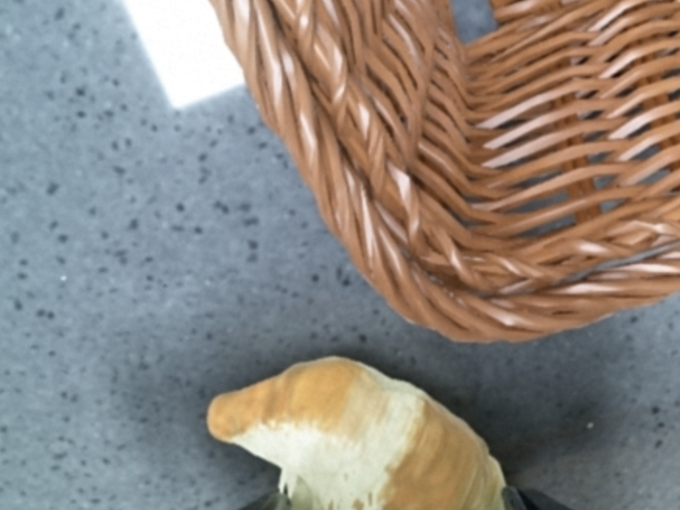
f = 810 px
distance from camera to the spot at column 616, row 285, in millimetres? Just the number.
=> 136
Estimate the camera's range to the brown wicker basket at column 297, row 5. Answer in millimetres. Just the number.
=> 118
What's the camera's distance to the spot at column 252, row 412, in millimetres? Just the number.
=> 190
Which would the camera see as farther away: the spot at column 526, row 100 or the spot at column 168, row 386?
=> spot at column 168, row 386
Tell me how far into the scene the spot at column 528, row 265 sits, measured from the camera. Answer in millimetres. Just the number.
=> 136
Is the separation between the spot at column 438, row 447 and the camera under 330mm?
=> Yes.
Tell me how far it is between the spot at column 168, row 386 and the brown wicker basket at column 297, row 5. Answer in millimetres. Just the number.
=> 123
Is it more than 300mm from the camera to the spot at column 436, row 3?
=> No.
